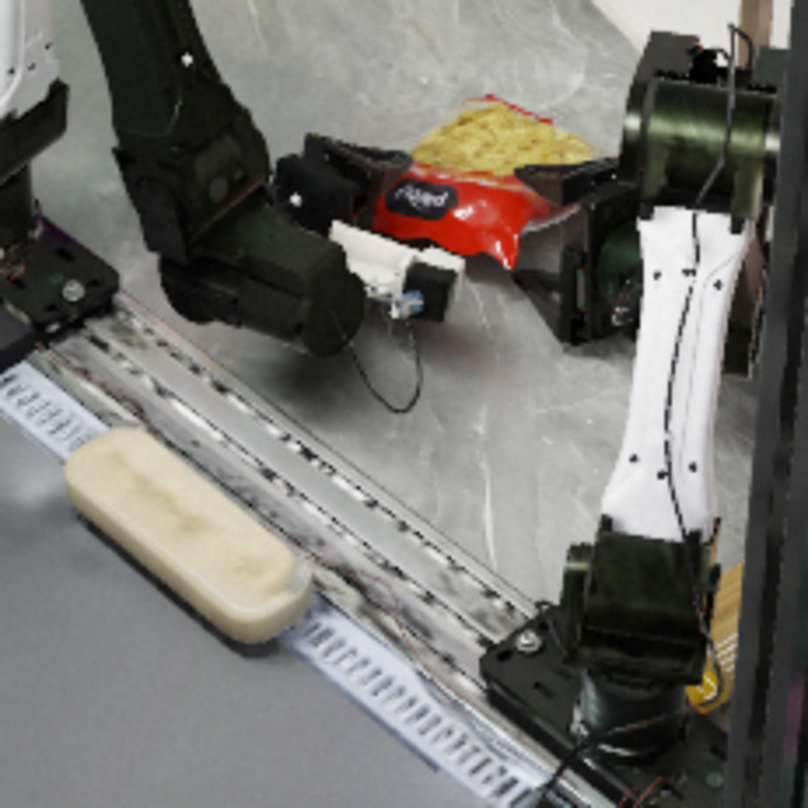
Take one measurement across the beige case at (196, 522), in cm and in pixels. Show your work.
True span ≈ 6.6 cm
Endpoints: (155, 573), (222, 493)
Span in pixels = √((222 − 155)² + (573 − 493)²) = 104 px
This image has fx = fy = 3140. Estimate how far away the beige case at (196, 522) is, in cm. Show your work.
Depth = focal length × true span ÷ span in pixels = 3140 × 6.6 ÷ 104 = 199.3 cm
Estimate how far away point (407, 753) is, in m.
1.905
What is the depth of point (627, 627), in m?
1.821
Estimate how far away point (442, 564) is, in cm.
201.0
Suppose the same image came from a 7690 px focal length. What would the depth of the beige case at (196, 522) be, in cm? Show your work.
Depth = focal length × true span ÷ span in pixels = 7690 × 6.6 ÷ 104 = 488.0 cm
